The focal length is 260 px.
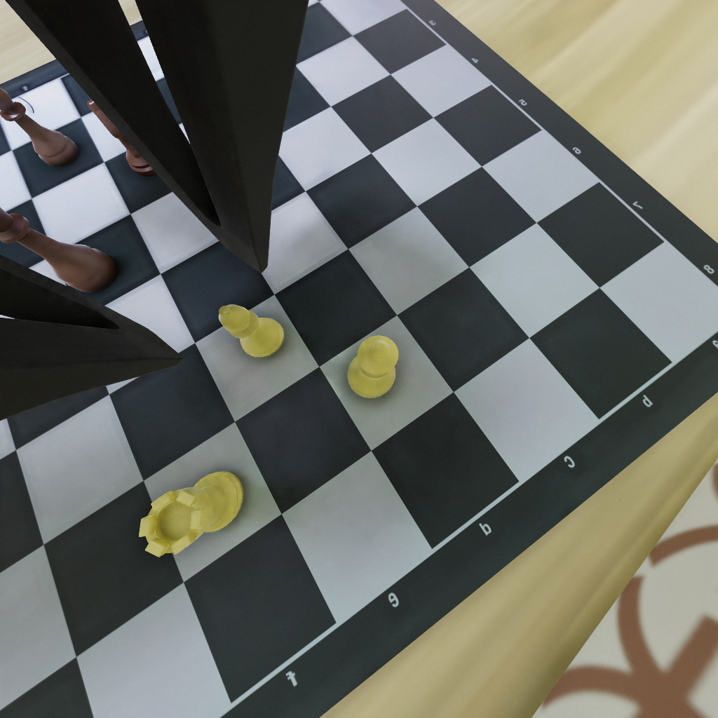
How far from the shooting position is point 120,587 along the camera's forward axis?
0.084m

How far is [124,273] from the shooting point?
112 mm

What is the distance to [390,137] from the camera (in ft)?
0.408

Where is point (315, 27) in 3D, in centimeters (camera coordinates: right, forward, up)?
(-2.4, 14.4, 18.5)

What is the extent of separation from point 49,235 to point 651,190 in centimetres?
26.9

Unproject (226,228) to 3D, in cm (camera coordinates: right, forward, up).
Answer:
(-3.0, 5.8, 2.9)

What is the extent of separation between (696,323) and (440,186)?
0.114 meters

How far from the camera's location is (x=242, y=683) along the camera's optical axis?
0.077 metres

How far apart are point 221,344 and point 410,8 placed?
0.213 m

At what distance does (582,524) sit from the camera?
102 millimetres

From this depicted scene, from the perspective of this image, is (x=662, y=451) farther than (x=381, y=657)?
Yes

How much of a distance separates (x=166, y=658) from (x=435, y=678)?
90 mm

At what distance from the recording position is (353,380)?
3.54 inches

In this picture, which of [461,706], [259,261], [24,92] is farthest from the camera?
[24,92]

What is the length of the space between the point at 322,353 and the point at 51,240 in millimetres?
106

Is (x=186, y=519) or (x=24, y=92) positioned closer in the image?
(x=186, y=519)

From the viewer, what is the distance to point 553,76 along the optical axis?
0.516 ft

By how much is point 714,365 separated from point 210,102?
0.163 metres

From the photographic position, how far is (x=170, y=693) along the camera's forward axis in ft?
0.254

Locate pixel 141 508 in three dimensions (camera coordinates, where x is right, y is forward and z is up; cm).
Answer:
(-7.5, 9.0, -5.2)

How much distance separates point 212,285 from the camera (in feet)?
0.357

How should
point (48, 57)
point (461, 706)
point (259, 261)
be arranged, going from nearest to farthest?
1. point (259, 261)
2. point (461, 706)
3. point (48, 57)
